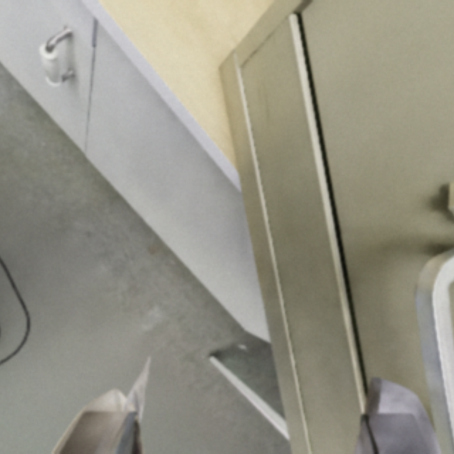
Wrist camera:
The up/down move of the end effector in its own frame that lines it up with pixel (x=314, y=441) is 20 cm down.
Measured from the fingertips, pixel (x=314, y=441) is 28 cm away.
